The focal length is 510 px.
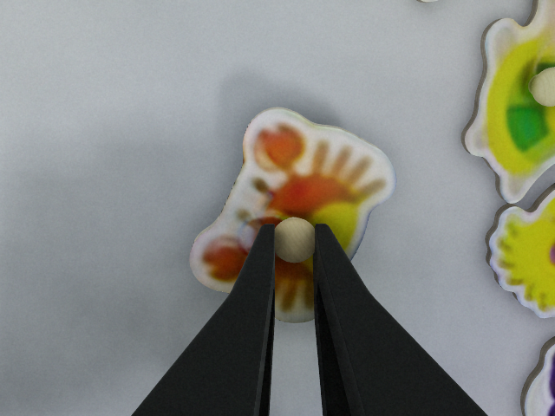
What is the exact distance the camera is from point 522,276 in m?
0.190

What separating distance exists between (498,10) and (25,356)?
0.212 metres

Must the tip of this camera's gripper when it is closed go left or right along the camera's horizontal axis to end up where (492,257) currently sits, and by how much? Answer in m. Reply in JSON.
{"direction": "right", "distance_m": 0.075}

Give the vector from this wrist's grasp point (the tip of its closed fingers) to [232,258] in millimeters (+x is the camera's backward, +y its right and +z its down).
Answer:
(-9, -17, 6)

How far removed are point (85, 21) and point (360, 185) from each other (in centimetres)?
10.2

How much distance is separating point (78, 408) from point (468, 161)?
18.0 cm

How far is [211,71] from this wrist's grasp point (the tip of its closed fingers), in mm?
68

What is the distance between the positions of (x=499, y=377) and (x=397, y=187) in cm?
9.4

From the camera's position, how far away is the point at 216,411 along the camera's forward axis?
71 millimetres

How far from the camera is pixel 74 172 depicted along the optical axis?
0.177 m

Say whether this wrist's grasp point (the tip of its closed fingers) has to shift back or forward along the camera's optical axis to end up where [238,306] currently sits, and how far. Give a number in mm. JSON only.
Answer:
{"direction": "back", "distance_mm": 40}

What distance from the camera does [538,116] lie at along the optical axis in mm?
172

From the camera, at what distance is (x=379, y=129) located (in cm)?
17.5

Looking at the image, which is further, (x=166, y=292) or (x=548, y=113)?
(x=166, y=292)

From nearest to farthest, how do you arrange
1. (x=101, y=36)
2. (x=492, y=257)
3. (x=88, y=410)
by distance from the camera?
1. (x=101, y=36)
2. (x=492, y=257)
3. (x=88, y=410)

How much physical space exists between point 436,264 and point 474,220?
0.070 feet

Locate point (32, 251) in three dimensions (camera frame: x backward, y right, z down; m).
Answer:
(-0.186, -0.089, 0.016)

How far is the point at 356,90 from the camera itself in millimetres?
171

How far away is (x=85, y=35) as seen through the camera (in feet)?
0.536

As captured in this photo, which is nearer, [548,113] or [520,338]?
[548,113]

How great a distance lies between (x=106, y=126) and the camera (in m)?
0.173

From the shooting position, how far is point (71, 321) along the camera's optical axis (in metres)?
0.195

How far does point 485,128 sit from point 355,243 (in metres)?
0.068

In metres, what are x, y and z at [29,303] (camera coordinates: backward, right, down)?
(-0.192, -0.094, 0.036)

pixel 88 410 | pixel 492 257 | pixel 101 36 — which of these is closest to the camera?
pixel 101 36

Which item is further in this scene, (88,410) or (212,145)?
(88,410)

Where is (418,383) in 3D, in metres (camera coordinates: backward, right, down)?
(-0.076, 0.021, 0.026)
